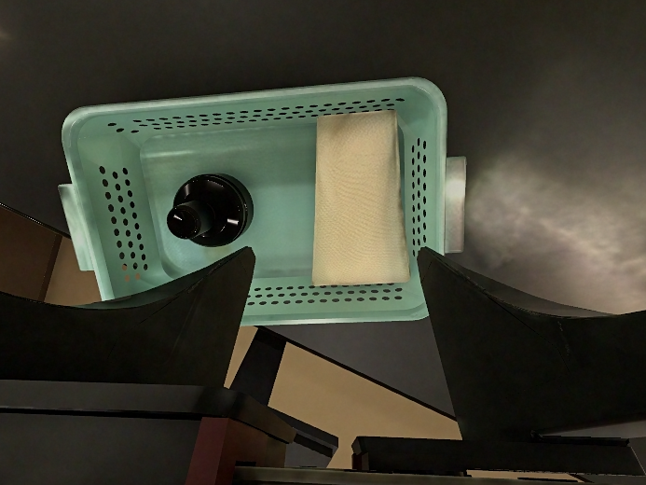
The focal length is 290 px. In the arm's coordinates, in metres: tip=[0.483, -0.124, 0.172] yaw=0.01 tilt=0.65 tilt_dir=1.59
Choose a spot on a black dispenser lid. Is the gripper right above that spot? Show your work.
Black dispenser lid: at (196, 219)
Going straight down, the gripper lands at: (337, 210)
Gap right in the picture ≈ -0.101 m
Gap up in the picture ≈ -0.001 m
Picture right, in the arm's axes = (cos(yaw), sin(yaw)) = (cos(0.01), sin(0.01)) = (1.000, 0.010)
Picture up, in the arm's axes = (-sin(yaw), cos(yaw)) = (-0.010, 1.000)
Move = gap right × picture right + gap up × picture up = -0.101 × (1.000, 0.010) + (-0.001) × (-0.010, 1.000) = (-0.101, -0.002) m
Goal = tip + move = (0.483, -0.124) + (-0.101, -0.002) = (0.382, -0.126) m
Distance to move = √((-0.101)² + (-0.002)²) = 0.101 m
Lined up (within 0.02 m)? 0.101 ≥ 0.02, so no
